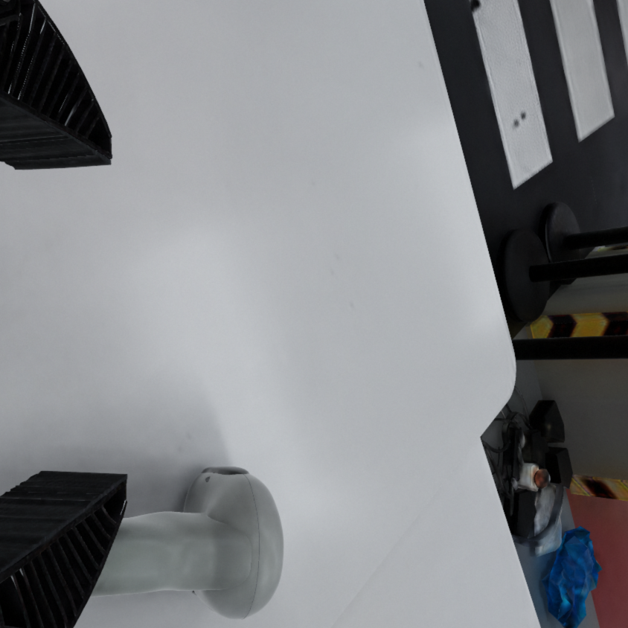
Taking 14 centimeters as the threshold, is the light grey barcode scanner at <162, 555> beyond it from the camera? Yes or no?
Yes.

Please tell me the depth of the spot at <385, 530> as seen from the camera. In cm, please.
49.9 centimeters.

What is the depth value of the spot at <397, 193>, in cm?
53.6 centimeters.

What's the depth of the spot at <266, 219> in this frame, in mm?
426 millimeters.

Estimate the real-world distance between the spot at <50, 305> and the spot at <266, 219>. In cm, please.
15.3 centimeters.

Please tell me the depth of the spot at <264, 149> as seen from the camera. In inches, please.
16.8 inches.

